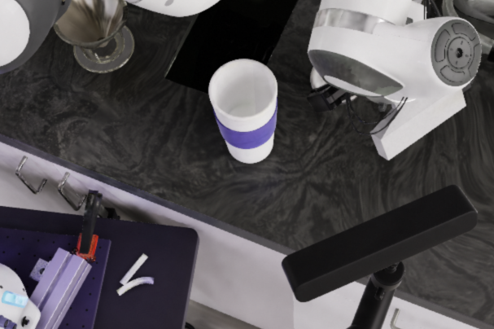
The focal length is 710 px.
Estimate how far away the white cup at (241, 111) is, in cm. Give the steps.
Actual size ≈ 8.4 cm
Edges: (213, 111), (276, 111)
Apparent size = 276 − 213 = 63 px
Depth = focal length × actual size ÷ apparent size = 710 × 8.4 ÷ 63 = 94.7 cm
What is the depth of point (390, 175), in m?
1.033
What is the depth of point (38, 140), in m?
1.071
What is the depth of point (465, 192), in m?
1.020
